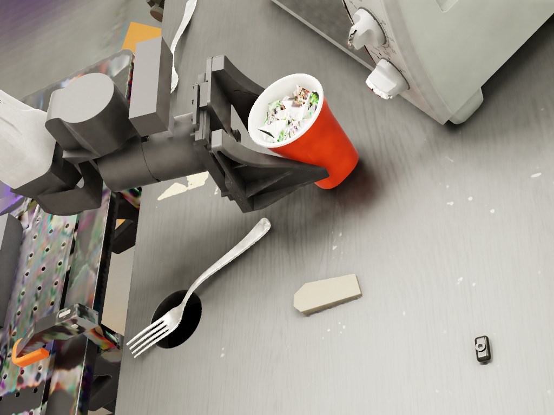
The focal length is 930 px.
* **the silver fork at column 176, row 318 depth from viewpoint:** 93.1 cm
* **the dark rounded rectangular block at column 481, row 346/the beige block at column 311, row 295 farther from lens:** The beige block
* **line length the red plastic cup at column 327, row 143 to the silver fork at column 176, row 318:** 23.8 cm
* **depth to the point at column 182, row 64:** 114.7 cm
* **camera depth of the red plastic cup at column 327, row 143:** 84.8 cm
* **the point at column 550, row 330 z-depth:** 70.8 cm
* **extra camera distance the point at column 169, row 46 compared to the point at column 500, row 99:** 33.4 cm
